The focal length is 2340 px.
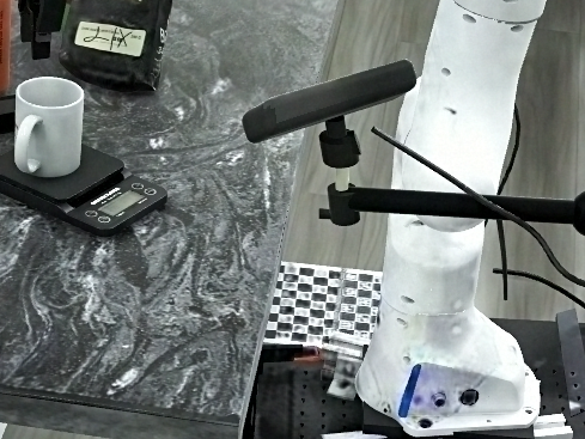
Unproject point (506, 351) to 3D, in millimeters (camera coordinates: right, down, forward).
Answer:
(255, 156, 2786)

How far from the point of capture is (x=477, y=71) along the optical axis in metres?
2.553

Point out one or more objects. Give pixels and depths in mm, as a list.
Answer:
- black coffee bag [113,34]: 3054 mm
- white mug [37,136]: 2783 mm
- black scale [104,195]: 2816 mm

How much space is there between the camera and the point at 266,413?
2886 mm

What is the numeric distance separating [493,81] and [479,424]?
17.54 inches

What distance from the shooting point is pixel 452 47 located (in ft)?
8.383

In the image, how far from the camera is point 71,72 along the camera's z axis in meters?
3.086

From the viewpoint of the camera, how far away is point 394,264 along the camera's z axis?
2.713 meters

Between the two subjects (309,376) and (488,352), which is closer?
(488,352)

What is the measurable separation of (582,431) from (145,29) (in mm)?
764

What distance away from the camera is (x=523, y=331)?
3.081 meters

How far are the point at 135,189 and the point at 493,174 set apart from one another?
48.6cm

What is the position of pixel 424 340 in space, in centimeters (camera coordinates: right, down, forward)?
(15.4, 14.1, 273.8)

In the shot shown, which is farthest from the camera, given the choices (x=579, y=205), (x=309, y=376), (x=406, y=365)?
(x=309, y=376)

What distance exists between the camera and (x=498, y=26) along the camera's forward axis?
2530 millimetres

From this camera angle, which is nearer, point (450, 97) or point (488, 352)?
point (450, 97)

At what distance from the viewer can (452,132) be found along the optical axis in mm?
2566

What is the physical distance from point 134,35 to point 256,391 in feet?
1.615
